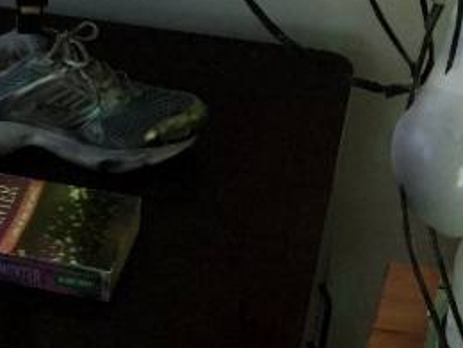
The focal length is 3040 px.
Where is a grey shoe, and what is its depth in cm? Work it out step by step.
Position in the image: (48, 82)
Edge pixels: (55, 153), (64, 28)
Size in the image = sqrt((64 - 55)**2 + (153 - 28)**2) = 125 px
True size ~ 11.4 cm
Distance = focal length * true size / size in the image = 3040 * 11.4 / 125 = 277.2 cm
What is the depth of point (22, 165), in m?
2.752
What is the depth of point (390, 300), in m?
2.644
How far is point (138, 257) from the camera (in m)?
2.653
